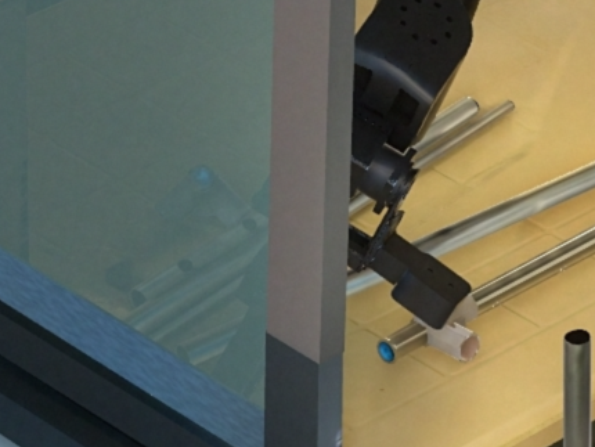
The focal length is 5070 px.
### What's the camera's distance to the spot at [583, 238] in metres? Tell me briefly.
Somewhere near 4.23 meters.

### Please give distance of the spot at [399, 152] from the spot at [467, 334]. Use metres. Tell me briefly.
Approximately 0.32 meters.

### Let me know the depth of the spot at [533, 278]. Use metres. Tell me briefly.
The spot at [533, 278] sits about 4.19 meters away.

